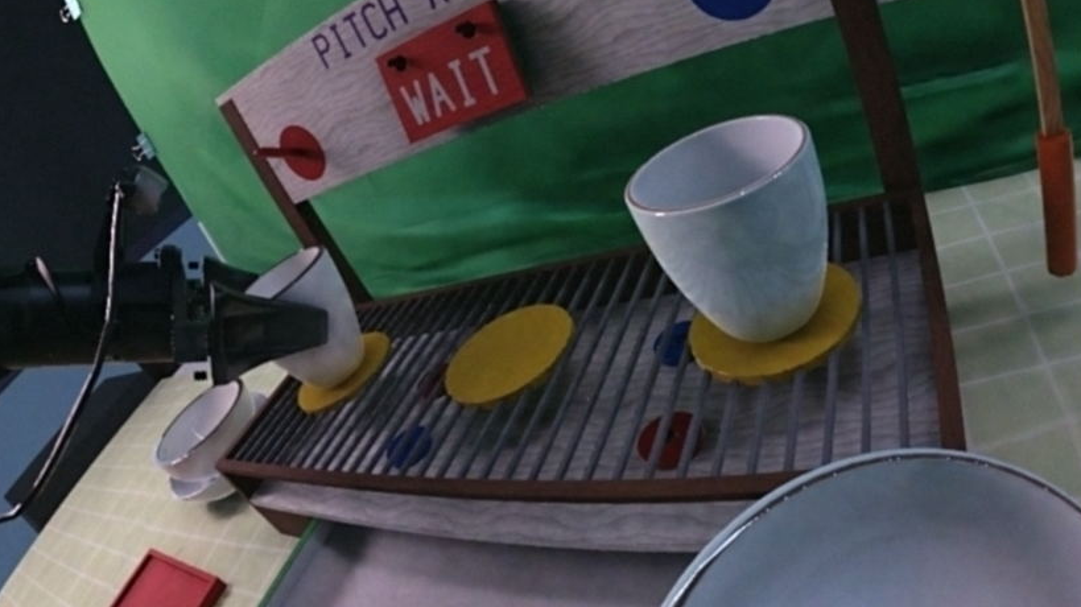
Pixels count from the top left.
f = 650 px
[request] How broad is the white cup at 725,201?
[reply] roughly 6.5cm
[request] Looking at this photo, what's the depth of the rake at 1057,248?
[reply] roughly 26.0cm
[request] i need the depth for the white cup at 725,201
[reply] roughly 20.5cm
